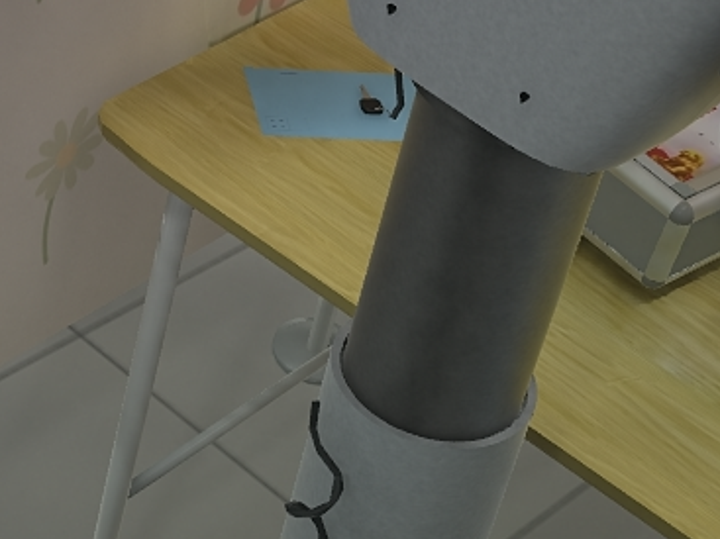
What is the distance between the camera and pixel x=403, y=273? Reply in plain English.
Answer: Close to 1.56 meters.
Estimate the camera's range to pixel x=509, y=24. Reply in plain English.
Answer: Depth: 1.37 meters.
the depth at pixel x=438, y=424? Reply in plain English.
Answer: About 1.62 meters.
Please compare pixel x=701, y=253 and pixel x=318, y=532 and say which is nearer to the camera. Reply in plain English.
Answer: Pixel x=318, y=532, I think.
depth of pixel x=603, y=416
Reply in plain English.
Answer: That's 1.89 meters.
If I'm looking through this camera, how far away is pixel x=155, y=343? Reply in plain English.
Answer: Pixel x=155, y=343 sits about 2.25 meters away.
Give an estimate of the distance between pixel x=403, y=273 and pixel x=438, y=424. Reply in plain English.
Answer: Approximately 0.13 meters.
